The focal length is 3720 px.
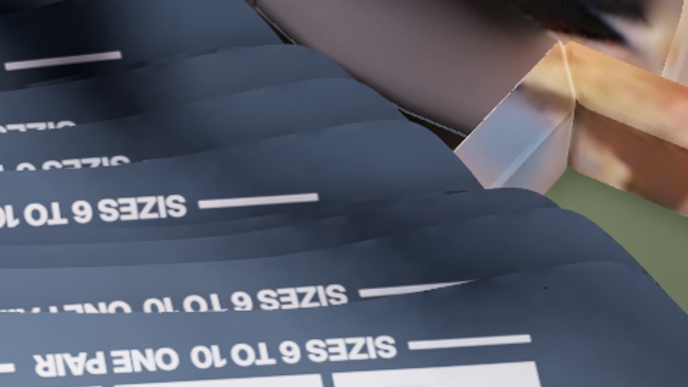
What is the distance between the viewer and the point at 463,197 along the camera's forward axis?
696mm

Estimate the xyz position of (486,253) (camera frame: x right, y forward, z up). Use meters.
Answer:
(0.026, 0.688, -0.011)

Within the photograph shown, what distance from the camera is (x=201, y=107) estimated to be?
71.2 cm

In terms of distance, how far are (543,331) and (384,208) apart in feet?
0.128

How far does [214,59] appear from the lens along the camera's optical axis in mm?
720

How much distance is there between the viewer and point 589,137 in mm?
1282

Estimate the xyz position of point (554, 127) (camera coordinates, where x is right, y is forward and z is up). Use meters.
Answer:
(0.071, 1.266, 0.022)

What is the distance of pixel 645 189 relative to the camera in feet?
4.205

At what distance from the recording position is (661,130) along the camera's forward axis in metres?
1.266

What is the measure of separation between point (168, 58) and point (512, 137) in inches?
21.36

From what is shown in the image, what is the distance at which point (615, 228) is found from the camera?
127.1 cm

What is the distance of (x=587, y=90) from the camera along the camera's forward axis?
4.200ft

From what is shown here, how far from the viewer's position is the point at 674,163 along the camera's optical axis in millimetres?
1269

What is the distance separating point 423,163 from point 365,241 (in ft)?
0.095

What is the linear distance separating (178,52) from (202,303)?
0.239ft

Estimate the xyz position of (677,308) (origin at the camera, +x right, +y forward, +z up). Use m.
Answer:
(0.061, 0.684, -0.021)

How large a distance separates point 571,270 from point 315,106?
0.211 ft

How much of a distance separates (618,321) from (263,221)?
6.8cm
